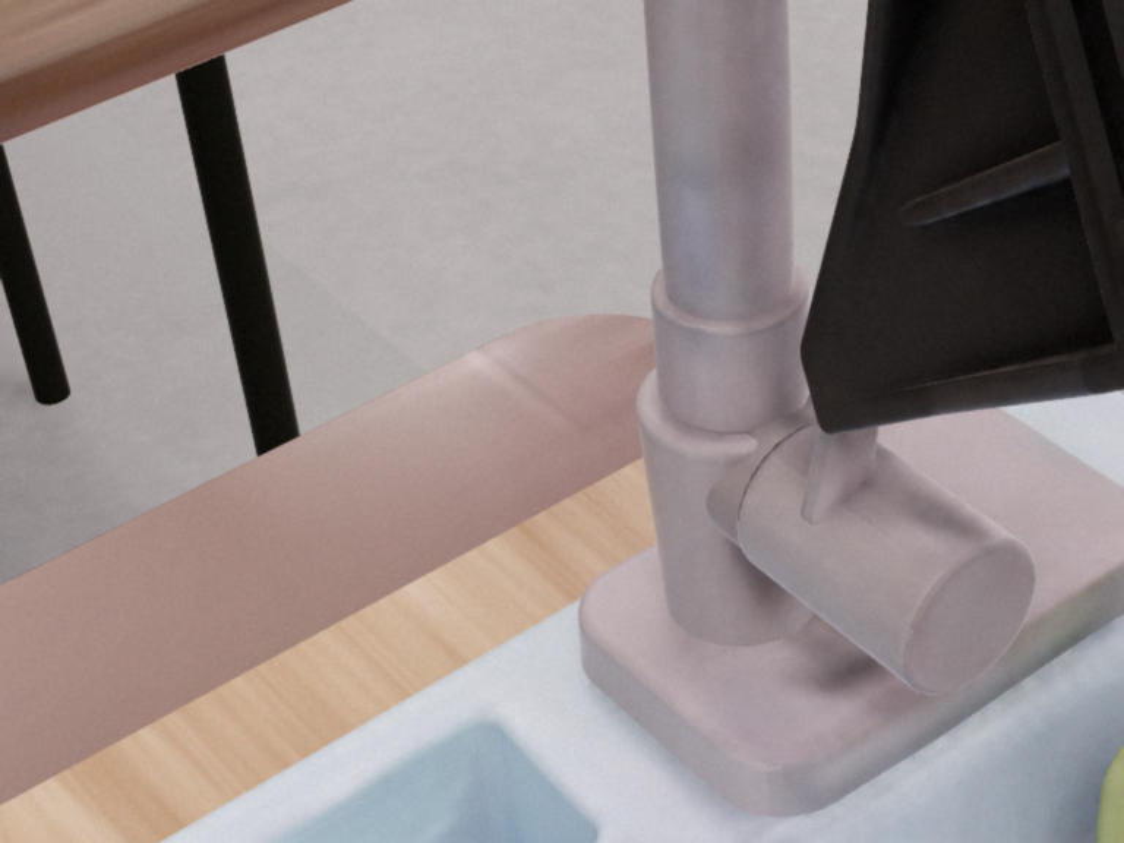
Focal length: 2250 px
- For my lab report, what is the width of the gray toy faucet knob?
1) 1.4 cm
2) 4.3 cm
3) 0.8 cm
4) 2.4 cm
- 4
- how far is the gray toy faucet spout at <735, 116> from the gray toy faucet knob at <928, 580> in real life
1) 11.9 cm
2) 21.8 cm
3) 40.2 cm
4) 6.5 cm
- 4
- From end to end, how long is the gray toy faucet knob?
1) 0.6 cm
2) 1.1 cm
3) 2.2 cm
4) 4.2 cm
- 4
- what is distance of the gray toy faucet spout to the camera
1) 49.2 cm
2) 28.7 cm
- 2
